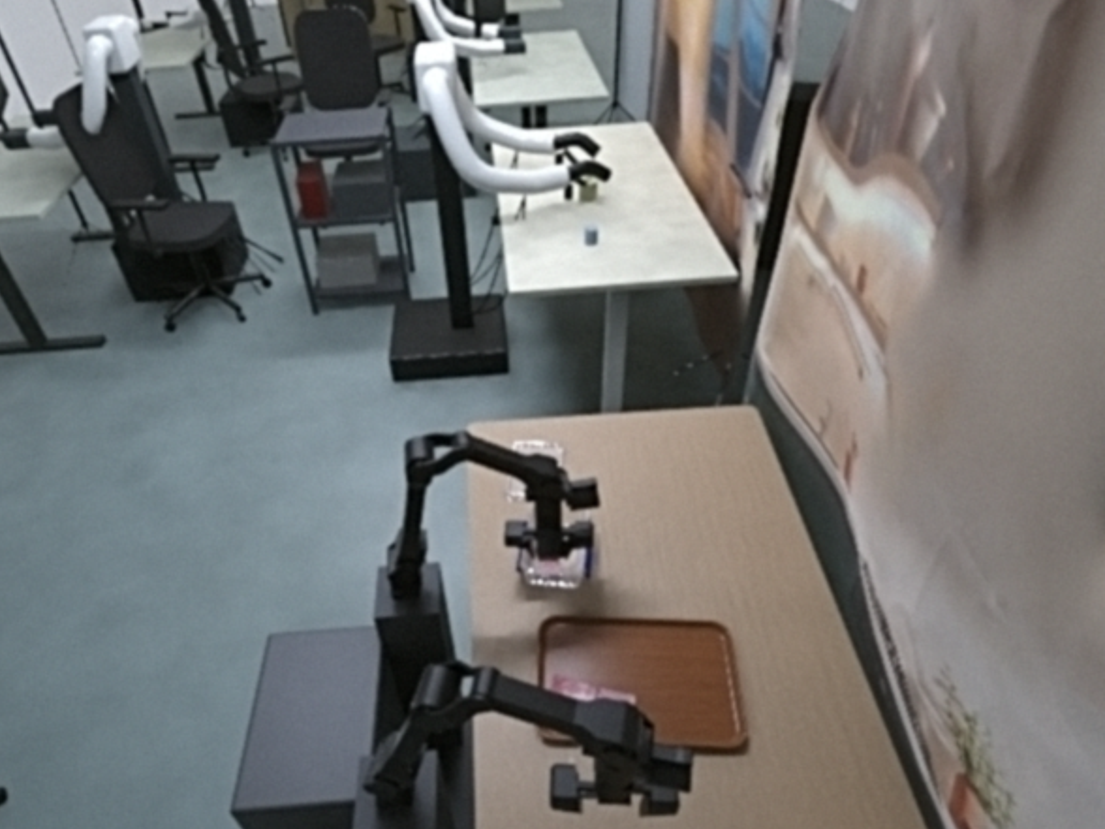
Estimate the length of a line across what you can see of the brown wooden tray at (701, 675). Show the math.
True span: about 38.8 cm
Edge pixels: (535, 677), (740, 685)
Span in the image = sqrt((740 - 535)^2 + (685 - 677)^2) = 205 px
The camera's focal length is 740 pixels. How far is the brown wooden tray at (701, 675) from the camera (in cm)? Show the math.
Depth = focal length * true span / span in the image = 740 * 38.8 / 205 = 140.1 cm
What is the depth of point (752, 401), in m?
2.16
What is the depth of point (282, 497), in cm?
291.5
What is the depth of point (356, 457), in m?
3.07
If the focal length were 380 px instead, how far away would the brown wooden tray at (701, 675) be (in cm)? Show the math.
Depth = focal length * true span / span in the image = 380 * 38.8 / 205 = 71.9 cm
